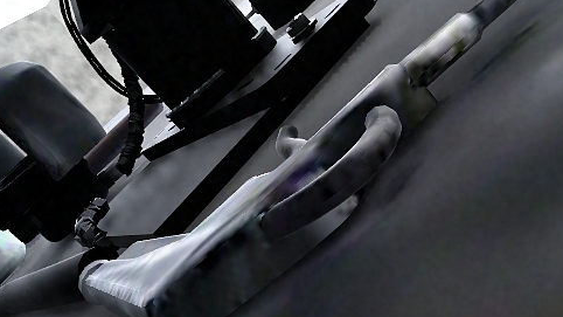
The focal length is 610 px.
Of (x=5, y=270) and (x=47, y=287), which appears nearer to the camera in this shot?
(x=47, y=287)

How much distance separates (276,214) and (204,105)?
0.615 feet

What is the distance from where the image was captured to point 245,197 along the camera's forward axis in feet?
0.434

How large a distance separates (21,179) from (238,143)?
245 mm

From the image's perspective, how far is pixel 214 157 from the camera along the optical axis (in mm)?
240

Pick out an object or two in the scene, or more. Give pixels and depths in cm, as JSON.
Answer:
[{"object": "black hose", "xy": [4, 300], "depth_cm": 31.4}, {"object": "spray gun", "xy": [215, 269], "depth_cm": 12.3}]

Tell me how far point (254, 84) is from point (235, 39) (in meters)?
0.058

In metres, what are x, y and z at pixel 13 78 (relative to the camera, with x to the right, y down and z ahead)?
(-0.184, -0.055, 0.427)

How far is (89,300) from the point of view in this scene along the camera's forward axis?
198 mm

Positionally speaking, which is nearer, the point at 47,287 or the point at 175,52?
the point at 47,287

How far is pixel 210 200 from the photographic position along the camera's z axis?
221 mm

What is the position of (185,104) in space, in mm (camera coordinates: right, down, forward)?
(-47, -26, 298)

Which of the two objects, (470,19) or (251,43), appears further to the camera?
(251,43)

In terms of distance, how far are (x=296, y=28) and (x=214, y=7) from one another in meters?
0.069

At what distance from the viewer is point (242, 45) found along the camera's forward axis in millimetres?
300

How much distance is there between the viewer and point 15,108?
1.366ft

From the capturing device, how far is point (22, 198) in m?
0.408

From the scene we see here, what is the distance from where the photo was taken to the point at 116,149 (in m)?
0.816
